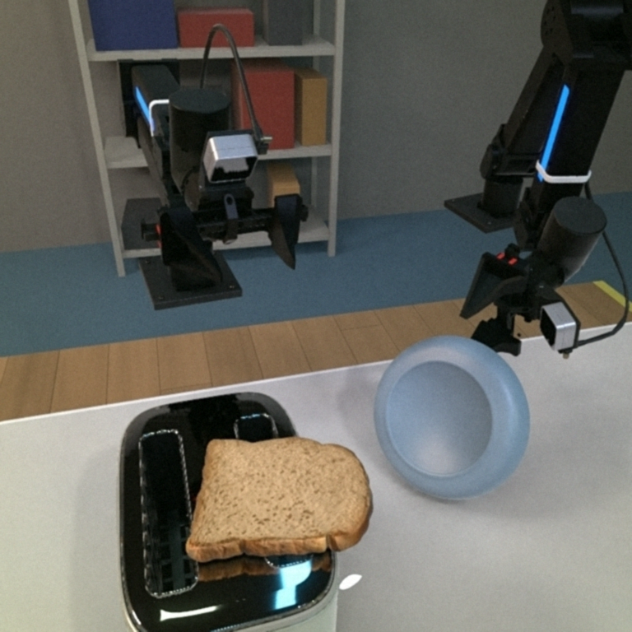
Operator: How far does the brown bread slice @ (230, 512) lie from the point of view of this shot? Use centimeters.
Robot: about 50.7 cm
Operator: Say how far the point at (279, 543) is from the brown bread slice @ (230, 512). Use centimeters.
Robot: about 5.1 cm
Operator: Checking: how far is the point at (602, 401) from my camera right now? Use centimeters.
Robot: about 95.1 cm
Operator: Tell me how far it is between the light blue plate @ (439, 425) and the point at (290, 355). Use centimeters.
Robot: about 155.6 cm
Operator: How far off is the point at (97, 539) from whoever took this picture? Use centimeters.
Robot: about 72.3 cm
